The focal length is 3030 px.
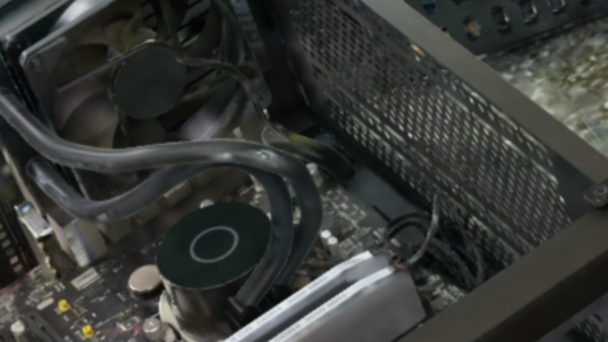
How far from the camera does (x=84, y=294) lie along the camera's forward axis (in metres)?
1.696

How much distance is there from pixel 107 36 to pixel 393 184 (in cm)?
19.3

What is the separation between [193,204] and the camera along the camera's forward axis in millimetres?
1724

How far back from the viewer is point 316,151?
66.40 inches

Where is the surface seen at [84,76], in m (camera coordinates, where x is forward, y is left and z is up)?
(1.615, 0.117, 0.050)

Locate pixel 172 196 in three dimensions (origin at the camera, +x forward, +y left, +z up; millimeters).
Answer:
(1726, 75, -14)

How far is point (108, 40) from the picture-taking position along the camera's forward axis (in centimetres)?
162.0

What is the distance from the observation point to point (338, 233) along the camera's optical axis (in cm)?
167.0

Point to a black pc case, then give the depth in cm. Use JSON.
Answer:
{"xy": [195, 313], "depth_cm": 160.2}

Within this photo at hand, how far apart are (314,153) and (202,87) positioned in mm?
76

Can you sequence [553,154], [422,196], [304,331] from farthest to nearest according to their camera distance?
[422,196]
[304,331]
[553,154]

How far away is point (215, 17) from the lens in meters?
1.656

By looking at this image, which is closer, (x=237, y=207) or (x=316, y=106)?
(x=237, y=207)

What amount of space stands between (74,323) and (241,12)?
0.644 ft

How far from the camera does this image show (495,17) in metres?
1.783

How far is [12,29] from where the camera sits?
161.2 cm

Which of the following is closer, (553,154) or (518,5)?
(553,154)

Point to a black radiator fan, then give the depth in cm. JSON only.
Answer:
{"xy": [101, 50], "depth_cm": 163.5}

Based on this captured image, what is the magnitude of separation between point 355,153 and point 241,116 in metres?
0.083
